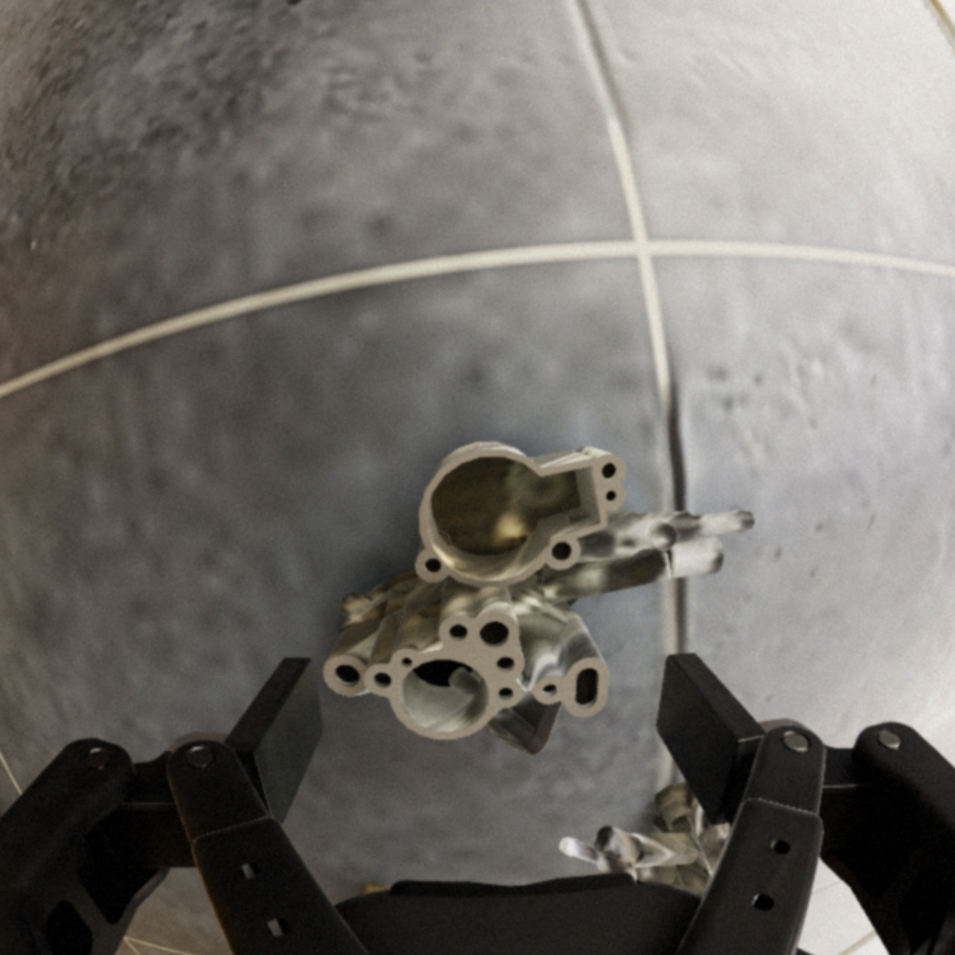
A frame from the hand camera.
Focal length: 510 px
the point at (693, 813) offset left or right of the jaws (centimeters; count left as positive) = -9.9
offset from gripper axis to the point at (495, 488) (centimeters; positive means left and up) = -0.3, 4.1
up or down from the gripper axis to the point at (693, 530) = up
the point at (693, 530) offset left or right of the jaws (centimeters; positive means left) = -6.3
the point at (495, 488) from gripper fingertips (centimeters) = 6.0
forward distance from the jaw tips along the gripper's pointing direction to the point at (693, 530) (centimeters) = 2.7
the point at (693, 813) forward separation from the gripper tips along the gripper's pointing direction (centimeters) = 4.9
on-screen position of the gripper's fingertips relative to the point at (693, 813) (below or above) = above
